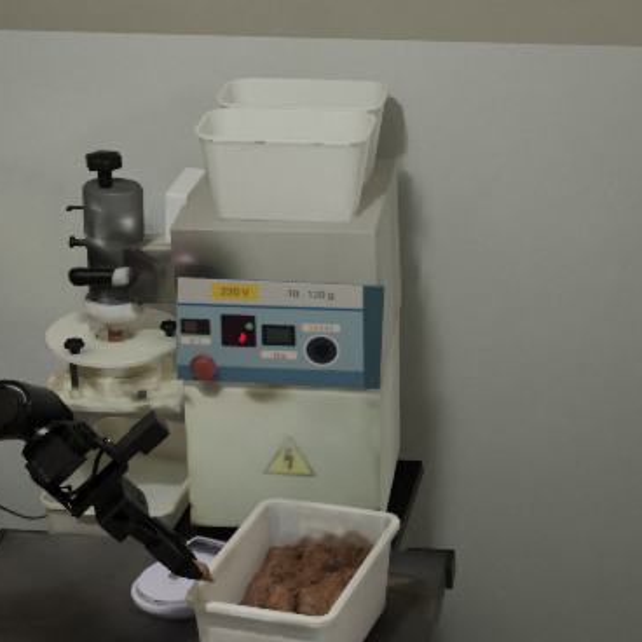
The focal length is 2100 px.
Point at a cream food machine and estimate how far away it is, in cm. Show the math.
Location: (278, 194)
Endpoints: (85, 313), (401, 301)
Size in pixels = √((401 - 85)² + (313 - 301)²) = 316 px
Real size ≈ 55.9 cm
Distance = focal length · real size / size in pixels = 2100 · 55.9 / 316 = 371.5 cm
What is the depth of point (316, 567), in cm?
315.2
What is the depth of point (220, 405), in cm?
365.9
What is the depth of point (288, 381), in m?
3.607
